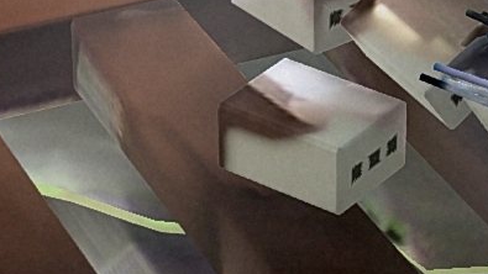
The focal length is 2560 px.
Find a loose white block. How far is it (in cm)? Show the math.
Position in the image: (307, 138)
Edge pixels: (220, 102), (400, 168)
Apparent size = √((400 − 220)² + (168 − 102)²) = 192 px
Physical size ≈ 4.1 cm
Distance from the camera = focal length × physical size ÷ apparent size = 2560 × 4.1 ÷ 192 = 54.7 cm
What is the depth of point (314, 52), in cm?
58.8
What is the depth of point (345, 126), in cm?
53.0
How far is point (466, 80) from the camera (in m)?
0.517
